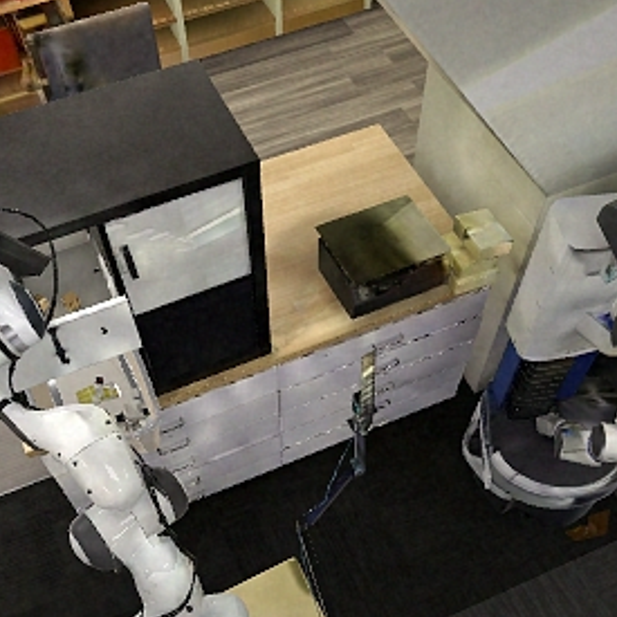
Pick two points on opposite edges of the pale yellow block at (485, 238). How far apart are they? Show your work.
True size ~ 17.3 cm
Opposite edges: (466, 213), (498, 255)
Size in the image = sqrt((498 - 466)**2 + (255 - 213)**2) = 53 px
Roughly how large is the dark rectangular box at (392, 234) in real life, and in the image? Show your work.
True size ~ 32.8 cm
Opposite edges: (334, 256), (428, 221)
Size in the image = sqrt((428 - 334)**2 + (256 - 221)**2) = 100 px
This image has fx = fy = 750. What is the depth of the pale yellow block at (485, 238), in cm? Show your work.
Distance from the camera = focal length * true size / size in the image = 750 * 17.3 / 53 = 244.8 cm
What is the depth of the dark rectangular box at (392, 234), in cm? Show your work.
Distance from the camera = focal length * true size / size in the image = 750 * 32.8 / 100 = 246.0 cm
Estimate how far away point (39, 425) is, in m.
1.234
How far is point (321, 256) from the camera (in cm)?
238.3
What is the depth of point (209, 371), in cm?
224.1
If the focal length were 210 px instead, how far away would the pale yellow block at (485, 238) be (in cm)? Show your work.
Distance from the camera = focal length * true size / size in the image = 210 * 17.3 / 53 = 68.5 cm
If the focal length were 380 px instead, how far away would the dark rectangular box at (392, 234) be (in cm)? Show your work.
Distance from the camera = focal length * true size / size in the image = 380 * 32.8 / 100 = 124.6 cm
